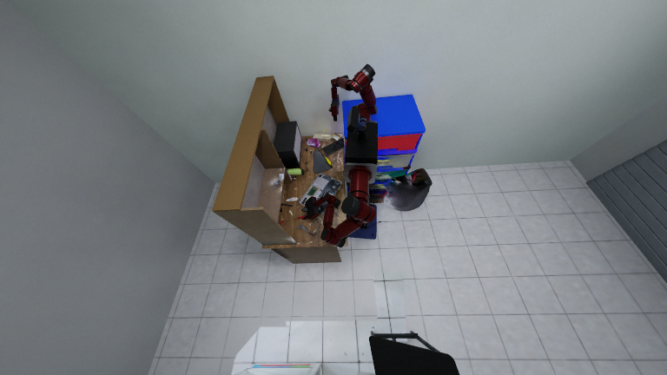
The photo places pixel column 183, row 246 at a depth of two hundred twenty centimetres.
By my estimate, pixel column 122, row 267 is one hundred sixty centimetres from the camera.
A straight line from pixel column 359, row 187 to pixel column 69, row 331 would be two hundred twelve centimetres long.
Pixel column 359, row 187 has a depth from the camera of one hundred six centimetres.
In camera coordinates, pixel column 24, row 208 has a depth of one hundred fourteen centimetres.
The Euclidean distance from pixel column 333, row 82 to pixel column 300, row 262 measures one hundred seventy-three centimetres.
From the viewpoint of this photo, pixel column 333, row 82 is one hundred thirty-five centimetres away.
